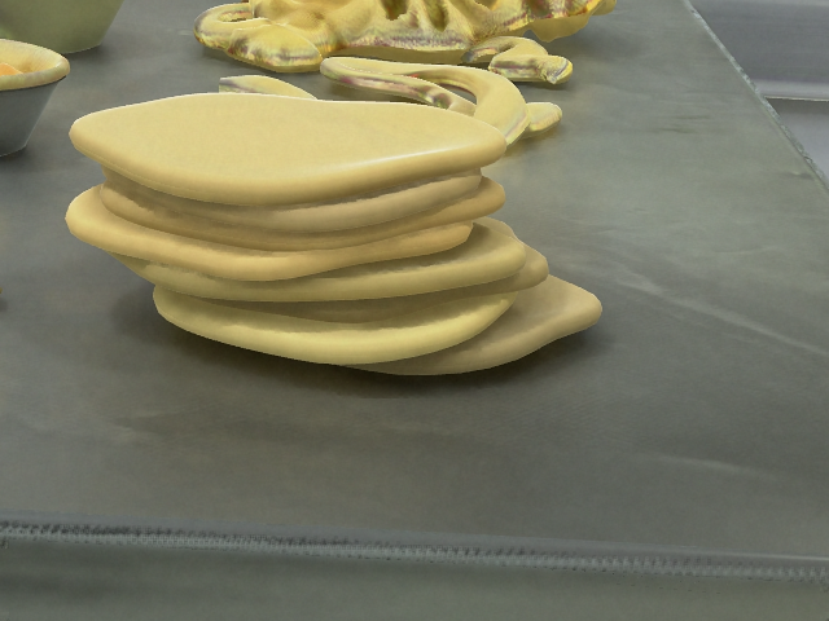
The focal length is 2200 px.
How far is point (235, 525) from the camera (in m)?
0.337
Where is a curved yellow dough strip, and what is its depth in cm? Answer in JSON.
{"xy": [514, 122], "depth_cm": 57.9}
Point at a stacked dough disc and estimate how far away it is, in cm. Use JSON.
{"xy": [158, 249], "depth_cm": 40.2}
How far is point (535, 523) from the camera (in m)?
0.345
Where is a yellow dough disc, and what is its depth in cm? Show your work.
Pixel: (169, 154)
Edge pixels: (70, 138), (489, 164)
Size in pixels = √((489 − 70)² + (164 − 138)²) = 420 px
Actual size ≈ 8.1 cm
Depth = focal length × actual size / size in pixels = 2200 × 8.1 / 420 = 42.4 cm
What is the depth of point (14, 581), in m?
0.337
